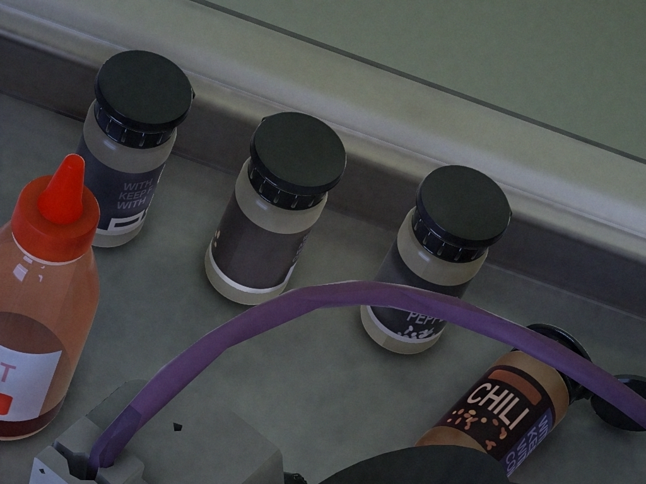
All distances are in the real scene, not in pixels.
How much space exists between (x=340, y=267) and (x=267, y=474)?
0.511 metres

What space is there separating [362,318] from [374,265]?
0.038 metres

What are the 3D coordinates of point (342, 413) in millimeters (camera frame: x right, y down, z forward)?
(9, 79, 1030)

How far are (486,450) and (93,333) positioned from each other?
18.5 centimetres

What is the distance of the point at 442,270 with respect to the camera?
3.298 feet

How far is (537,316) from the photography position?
43.25 inches

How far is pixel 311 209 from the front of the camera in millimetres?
1000

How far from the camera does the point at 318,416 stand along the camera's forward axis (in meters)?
1.025

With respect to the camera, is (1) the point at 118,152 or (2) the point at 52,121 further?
(2) the point at 52,121

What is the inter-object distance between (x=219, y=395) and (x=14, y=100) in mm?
185

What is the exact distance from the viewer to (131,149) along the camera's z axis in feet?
3.249

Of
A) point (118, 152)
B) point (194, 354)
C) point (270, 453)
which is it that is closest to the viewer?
point (194, 354)

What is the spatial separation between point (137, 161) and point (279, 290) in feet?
0.337

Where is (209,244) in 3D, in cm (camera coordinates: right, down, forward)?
(-5.3, 0.1, 105.1)

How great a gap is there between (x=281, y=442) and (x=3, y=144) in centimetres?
19.9

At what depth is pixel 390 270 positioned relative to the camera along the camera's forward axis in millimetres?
1028

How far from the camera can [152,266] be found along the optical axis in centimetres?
104.8

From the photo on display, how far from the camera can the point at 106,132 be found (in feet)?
3.241

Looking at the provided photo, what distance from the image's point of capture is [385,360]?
105.5 cm

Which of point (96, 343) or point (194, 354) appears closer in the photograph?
point (194, 354)

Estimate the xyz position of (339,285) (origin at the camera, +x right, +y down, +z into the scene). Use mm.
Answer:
(4, 11, 546)

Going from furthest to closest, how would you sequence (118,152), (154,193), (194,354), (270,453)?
(154,193)
(118,152)
(270,453)
(194,354)

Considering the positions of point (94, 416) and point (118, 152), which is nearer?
point (94, 416)
